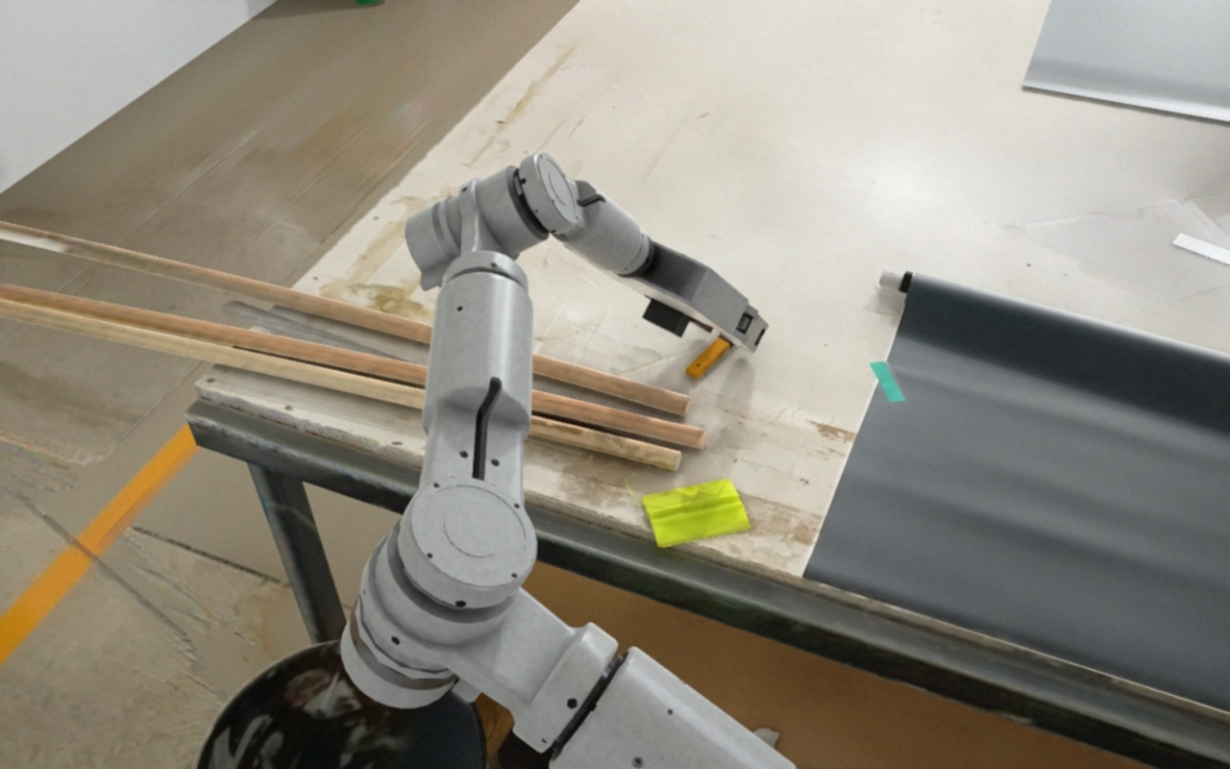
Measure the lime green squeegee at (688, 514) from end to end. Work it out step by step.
Actual size ≈ 9.3 cm
Edge pixels: (650, 522), (741, 503)
Apparent size = sqrt((741 - 650)^2 + (522 - 503)^2) = 93 px
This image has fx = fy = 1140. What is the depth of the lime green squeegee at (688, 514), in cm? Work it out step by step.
Distance from the camera = focal length * actual size / apparent size = 1140 * 9.3 / 93 = 114.0 cm
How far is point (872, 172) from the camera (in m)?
1.56
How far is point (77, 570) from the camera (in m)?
2.30
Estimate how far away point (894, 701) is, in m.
1.80
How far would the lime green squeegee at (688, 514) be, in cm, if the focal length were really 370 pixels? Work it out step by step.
Distance from the camera = focal length * actual size / apparent size = 370 * 9.3 / 93 = 37.0 cm
